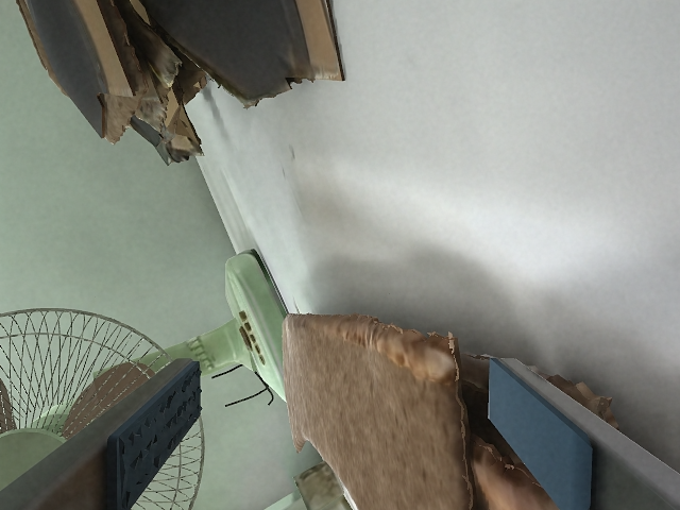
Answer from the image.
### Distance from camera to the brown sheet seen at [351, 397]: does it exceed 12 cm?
Yes.

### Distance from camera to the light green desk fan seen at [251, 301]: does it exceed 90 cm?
No.

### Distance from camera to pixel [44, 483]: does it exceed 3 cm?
Yes.

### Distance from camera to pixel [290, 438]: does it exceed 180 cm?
No.

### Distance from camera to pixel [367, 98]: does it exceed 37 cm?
No.

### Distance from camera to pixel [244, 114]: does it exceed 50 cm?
No.

